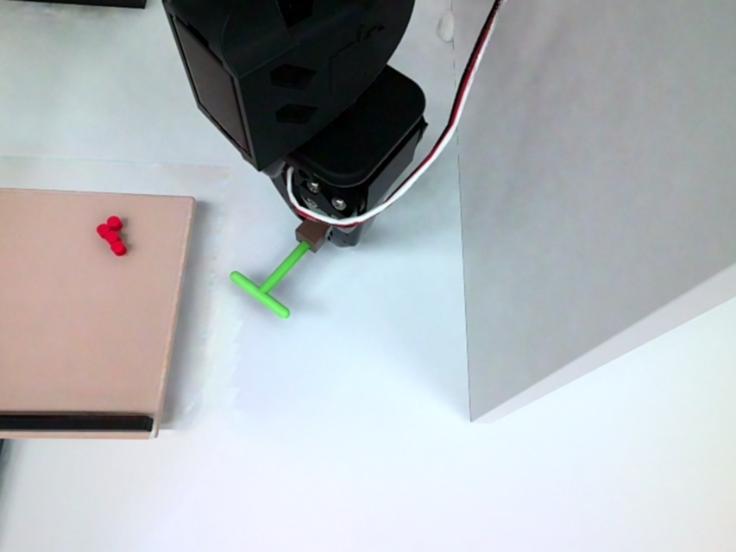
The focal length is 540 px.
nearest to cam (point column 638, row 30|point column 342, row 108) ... point column 638, row 30
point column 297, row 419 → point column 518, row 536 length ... 0.110 m
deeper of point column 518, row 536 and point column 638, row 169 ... point column 518, row 536
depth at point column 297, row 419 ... 0.248 m
